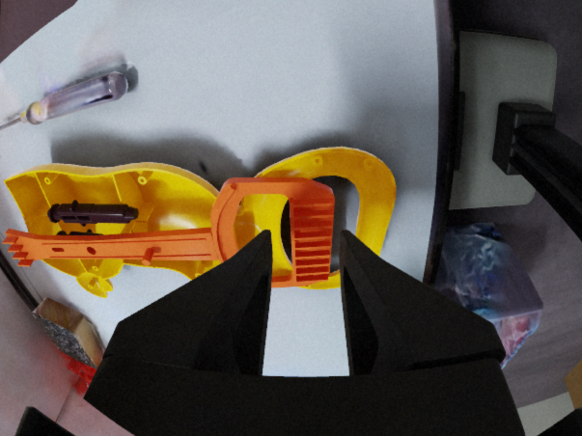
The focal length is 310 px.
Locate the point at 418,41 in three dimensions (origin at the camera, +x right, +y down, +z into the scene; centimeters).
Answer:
(5.0, -7.0, 10.0)

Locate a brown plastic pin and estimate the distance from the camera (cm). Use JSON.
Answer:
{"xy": [113, 211], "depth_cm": 13.1}

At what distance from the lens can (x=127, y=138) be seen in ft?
0.462

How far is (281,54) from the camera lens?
0.111 m

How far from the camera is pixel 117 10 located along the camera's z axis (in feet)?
0.335

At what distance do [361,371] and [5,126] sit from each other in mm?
239

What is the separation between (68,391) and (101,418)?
8.8 cm

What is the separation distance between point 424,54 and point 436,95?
0.062 ft

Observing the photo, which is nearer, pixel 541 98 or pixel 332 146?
pixel 332 146

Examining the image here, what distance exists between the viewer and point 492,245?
872mm

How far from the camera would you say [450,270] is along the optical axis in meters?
0.801

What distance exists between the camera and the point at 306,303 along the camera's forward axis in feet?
0.639

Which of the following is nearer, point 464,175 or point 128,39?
point 128,39

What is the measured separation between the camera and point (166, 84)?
12.3 cm

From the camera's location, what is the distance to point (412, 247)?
15.9 cm

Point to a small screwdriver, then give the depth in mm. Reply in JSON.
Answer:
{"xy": [94, 87], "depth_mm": 111}

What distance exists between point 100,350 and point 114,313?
0.109 m

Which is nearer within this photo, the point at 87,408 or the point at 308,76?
the point at 308,76

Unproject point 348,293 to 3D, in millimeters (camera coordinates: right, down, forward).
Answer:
(20, 27, 104)
